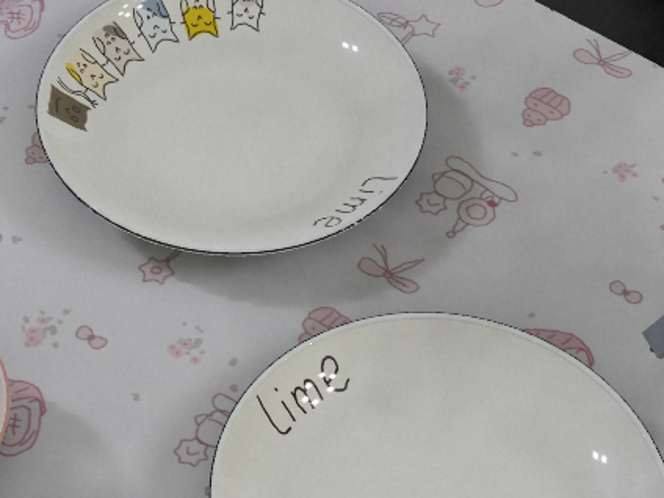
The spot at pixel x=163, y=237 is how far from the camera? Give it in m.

0.941

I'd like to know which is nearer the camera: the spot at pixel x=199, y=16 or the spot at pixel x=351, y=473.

spot at pixel x=351, y=473

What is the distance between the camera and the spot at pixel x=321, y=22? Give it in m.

1.049

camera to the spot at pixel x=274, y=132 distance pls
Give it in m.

1.016

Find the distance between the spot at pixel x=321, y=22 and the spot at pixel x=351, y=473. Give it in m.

0.280

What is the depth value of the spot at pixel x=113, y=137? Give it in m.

1.004

